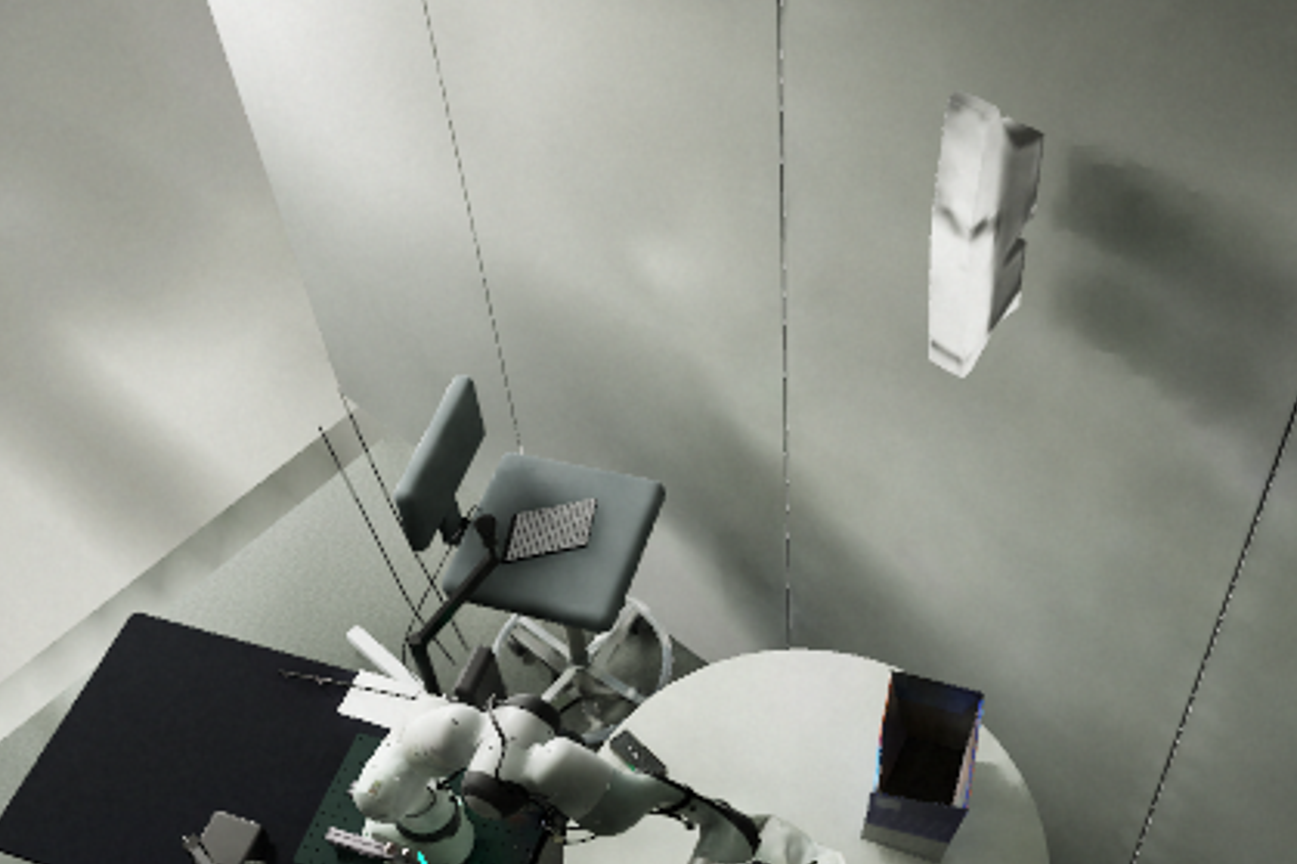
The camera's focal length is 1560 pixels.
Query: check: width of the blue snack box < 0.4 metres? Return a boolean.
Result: True
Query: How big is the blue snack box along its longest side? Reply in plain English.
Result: The maximum extent of the blue snack box is roughly 0.32 metres.
